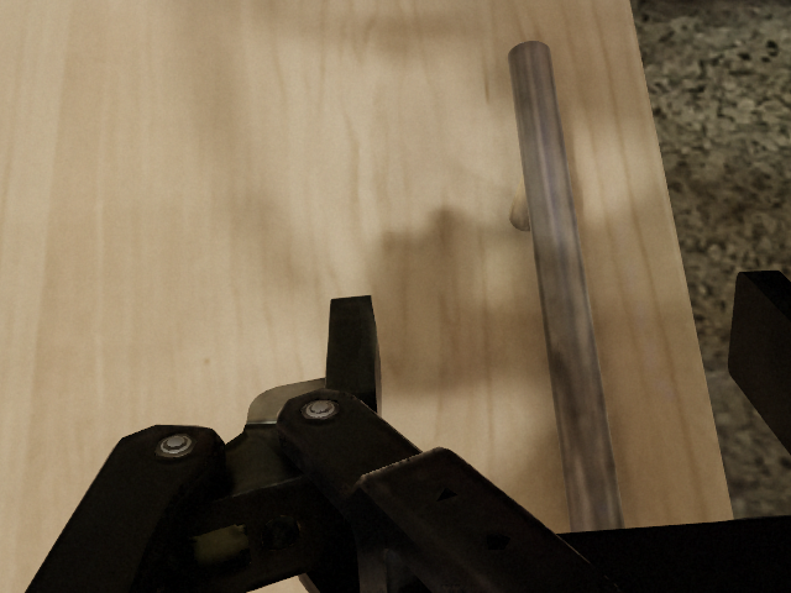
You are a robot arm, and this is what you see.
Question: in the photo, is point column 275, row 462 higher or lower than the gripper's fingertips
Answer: lower

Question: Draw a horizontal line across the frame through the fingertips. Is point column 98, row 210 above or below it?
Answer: above

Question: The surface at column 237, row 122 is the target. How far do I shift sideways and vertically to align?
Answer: left: 2.8 inches / up: 0.7 inches

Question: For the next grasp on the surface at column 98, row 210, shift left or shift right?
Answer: left

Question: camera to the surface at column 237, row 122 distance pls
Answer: ~10.3 inches

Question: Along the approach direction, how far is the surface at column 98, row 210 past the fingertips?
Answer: ~3.5 inches

